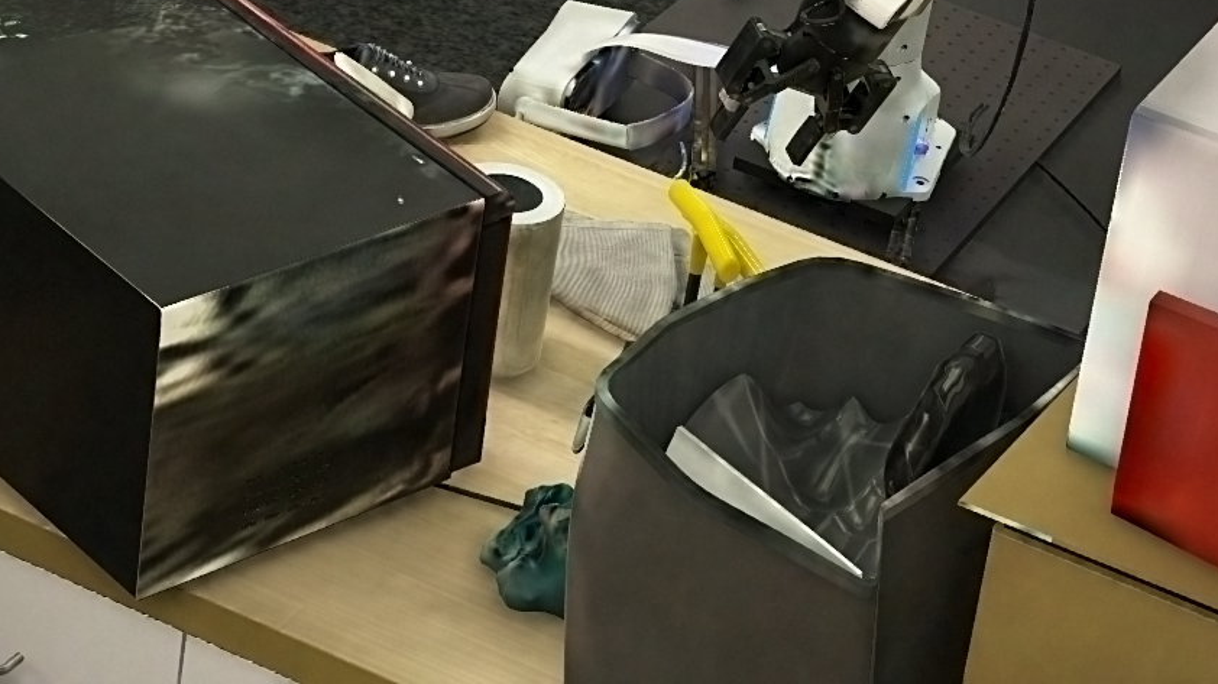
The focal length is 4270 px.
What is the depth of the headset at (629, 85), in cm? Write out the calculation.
Real size ≈ 16.7 cm
Edges: (529, 50), (691, 108)
Apparent size = √((691 − 529)² + (108 − 50)²) = 172 px
Distance = focal length × real size / apparent size = 4270 × 16.7 / 172 = 414.6 cm
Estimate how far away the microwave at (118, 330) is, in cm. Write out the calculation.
Real size ≈ 41.9 cm
Edges: (7, 482), (321, 55)
Apparent size = √((321 − 7)² + (482 − 55)²) = 530 px
Distance = focal length × real size / apparent size = 4270 × 41.9 / 530 = 337.6 cm
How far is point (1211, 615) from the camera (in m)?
2.858
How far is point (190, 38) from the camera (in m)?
3.405
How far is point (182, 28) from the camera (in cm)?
341.7
